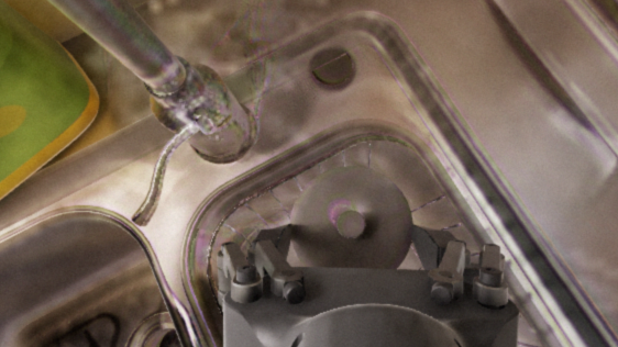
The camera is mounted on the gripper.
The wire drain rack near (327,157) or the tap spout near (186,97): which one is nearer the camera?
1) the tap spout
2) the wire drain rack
1
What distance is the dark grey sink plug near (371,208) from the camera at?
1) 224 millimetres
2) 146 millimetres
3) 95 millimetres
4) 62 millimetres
1
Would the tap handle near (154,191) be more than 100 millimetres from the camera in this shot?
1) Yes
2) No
1
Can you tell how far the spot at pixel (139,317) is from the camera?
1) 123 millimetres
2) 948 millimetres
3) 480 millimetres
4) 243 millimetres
3
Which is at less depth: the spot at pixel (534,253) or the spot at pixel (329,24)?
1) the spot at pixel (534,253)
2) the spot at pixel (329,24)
1
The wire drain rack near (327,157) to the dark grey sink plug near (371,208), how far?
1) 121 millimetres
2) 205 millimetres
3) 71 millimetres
3
